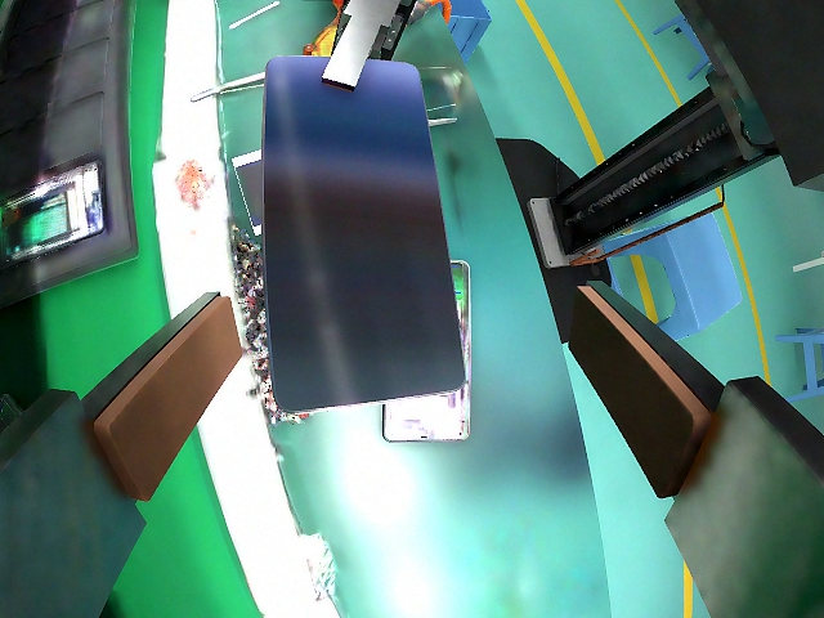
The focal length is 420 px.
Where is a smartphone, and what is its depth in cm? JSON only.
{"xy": [370, 321], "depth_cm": 16.3}
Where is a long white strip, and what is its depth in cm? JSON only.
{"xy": [198, 70], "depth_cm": 35.7}
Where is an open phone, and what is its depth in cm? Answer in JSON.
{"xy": [72, 216], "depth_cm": 29.7}
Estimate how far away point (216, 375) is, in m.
0.077
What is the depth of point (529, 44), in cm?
153.2
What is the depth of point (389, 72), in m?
0.187
